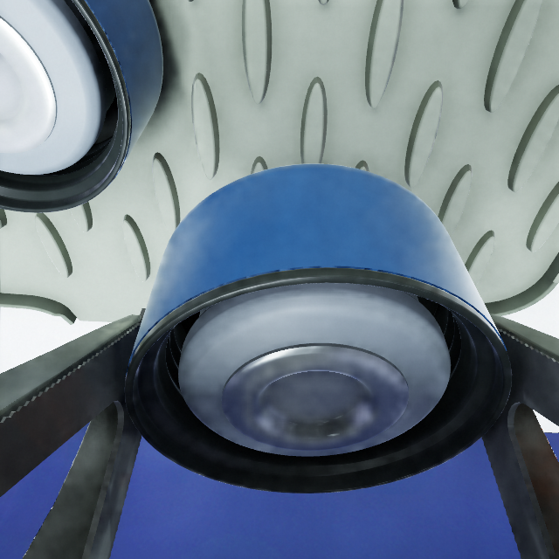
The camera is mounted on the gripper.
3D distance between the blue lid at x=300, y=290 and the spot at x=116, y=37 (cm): 6.3
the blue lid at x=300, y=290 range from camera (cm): 6.3
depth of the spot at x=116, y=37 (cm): 8.3
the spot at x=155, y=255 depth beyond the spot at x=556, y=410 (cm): 10.7
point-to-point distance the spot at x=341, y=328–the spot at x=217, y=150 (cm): 8.8
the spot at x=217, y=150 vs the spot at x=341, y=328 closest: spot at x=341, y=328
